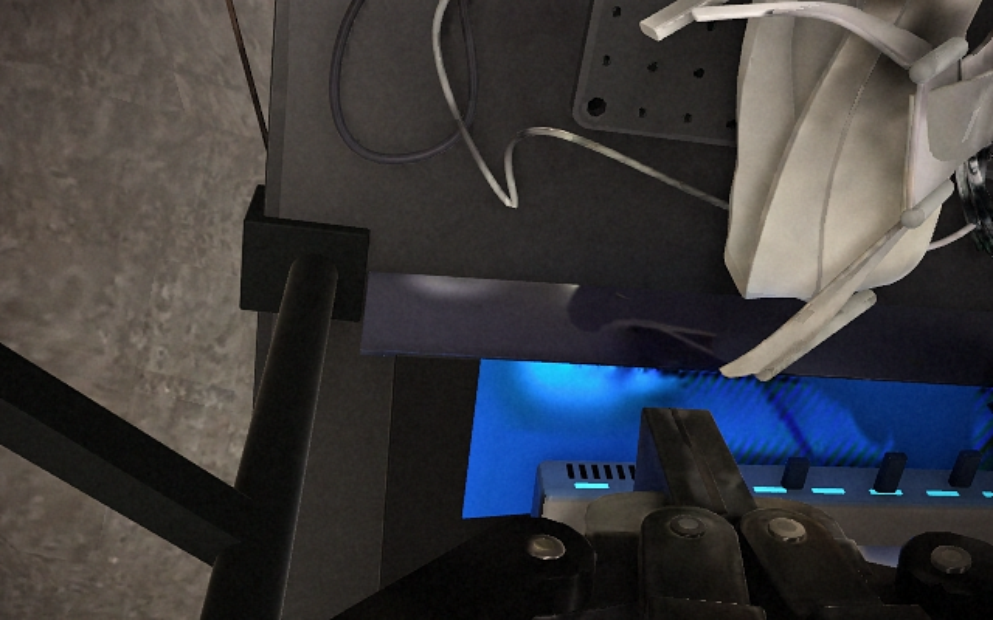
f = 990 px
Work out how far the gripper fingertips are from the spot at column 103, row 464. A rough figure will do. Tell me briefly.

24cm from the fingertips.

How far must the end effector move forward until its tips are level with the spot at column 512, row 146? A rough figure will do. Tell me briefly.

38cm along the approach axis.

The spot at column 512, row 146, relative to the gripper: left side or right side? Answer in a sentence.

I'd say left.

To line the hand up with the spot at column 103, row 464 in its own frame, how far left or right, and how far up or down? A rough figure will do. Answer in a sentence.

Shift 17cm left and 8cm down.

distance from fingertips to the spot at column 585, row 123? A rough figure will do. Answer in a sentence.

I'd put it at 39cm.

